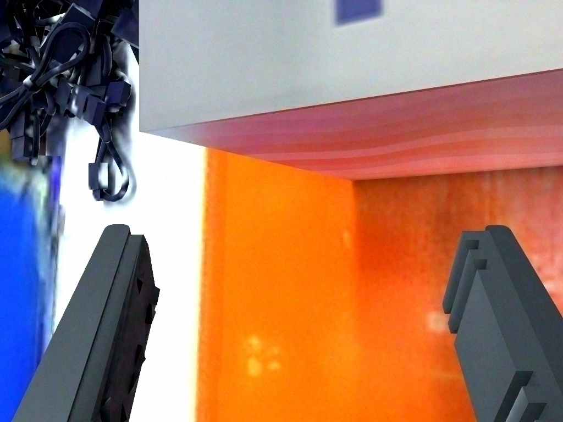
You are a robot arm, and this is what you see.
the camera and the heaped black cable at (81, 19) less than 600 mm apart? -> yep
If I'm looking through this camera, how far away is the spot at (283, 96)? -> 104 mm
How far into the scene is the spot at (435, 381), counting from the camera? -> 208 mm
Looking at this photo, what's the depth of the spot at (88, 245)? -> 304 mm
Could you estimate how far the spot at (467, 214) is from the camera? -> 204 mm
